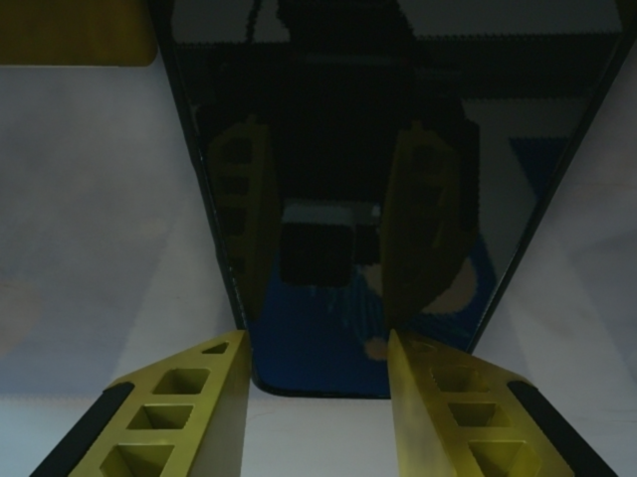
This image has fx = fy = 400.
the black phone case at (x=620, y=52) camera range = 0.062 metres
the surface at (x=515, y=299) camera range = 0.124 metres
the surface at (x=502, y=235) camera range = 0.091 metres
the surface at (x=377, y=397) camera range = 0.154 metres
